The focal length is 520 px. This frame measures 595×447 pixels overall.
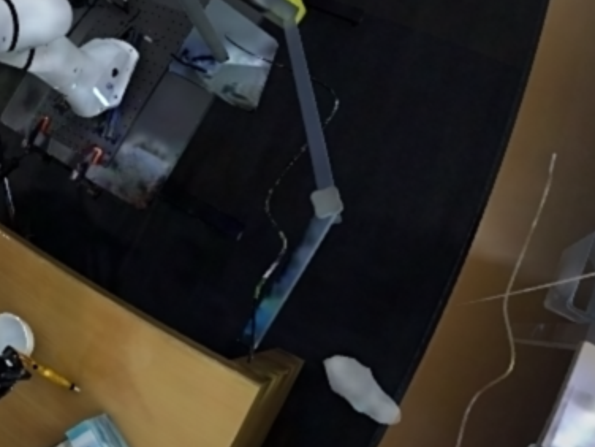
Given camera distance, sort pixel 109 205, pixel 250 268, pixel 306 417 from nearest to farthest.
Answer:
pixel 306 417
pixel 250 268
pixel 109 205

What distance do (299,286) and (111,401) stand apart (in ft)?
2.99

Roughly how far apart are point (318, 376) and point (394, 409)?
0.965 ft

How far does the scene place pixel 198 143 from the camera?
1989 millimetres

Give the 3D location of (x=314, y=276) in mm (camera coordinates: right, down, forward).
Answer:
(59, 187, 1828)

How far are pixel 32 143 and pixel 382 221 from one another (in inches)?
46.53

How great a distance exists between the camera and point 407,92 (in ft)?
6.24

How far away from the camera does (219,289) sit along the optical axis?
1.87m

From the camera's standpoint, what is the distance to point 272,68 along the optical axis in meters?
2.00

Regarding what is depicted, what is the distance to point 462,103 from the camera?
1.86 metres

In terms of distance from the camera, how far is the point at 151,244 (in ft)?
6.36

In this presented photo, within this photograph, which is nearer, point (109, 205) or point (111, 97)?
point (111, 97)

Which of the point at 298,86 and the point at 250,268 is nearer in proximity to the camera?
the point at 298,86

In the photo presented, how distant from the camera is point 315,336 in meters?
1.79

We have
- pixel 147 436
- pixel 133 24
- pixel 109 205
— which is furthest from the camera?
pixel 109 205

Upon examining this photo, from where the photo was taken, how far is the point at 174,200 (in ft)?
6.02

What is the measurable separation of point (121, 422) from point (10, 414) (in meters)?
0.31

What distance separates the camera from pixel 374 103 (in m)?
1.91

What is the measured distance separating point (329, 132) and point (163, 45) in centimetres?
82.5

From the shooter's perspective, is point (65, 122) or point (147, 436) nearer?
point (147, 436)

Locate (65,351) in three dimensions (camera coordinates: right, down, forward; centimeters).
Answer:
(-52.0, 29.4, 106.7)

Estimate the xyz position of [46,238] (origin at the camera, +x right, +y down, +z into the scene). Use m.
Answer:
(-1.059, 0.071, 2.015)

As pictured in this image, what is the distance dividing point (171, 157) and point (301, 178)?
2.544ft
